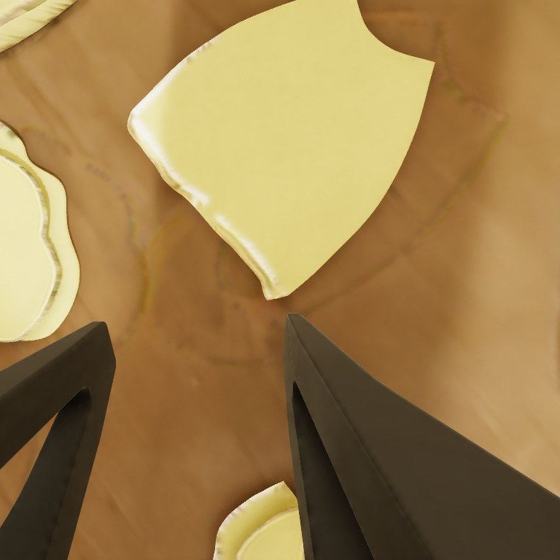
(1) How far to go forward till I'm level with the bell shaped cutout seen at <295, 86>? A rough figure will do.
Solution: 9 cm
(2) How far to go forward till I'm level with the cloud shaped cutout seen at <69, 272>? A rough figure will do.
Solution: 6 cm
(3) How far to go forward till I'm level with pixel <378, 39>? A rough figure will do.
Solution: 10 cm
